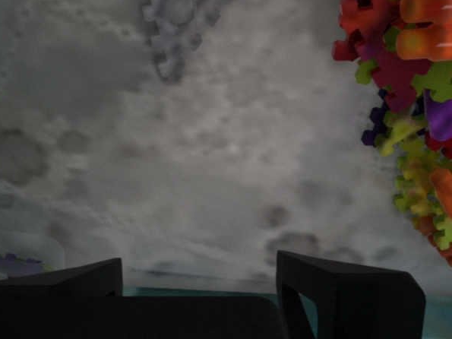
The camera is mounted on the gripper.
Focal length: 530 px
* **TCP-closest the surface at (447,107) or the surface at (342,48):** the surface at (342,48)
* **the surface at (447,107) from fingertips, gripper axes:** 12 cm to the right; 5 cm up; 9 cm forward
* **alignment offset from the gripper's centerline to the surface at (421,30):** 9 cm to the right; 9 cm up
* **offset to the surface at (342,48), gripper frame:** 6 cm to the right; 8 cm up; 6 cm forward
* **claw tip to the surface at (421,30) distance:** 13 cm
